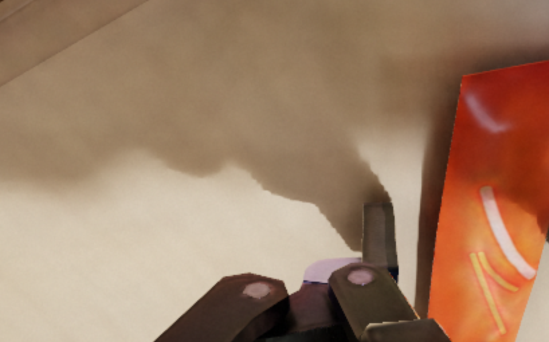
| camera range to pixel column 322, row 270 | 13.4 centimetres. |
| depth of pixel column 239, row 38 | 13.9 centimetres. |
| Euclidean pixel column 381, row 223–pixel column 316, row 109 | 2.9 centimetres. |
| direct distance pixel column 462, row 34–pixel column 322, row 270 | 5.5 centimetres. |
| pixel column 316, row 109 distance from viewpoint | 14.7 centimetres. |
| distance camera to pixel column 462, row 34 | 13.2 centimetres. |
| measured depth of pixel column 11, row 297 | 20.0 centimetres. |
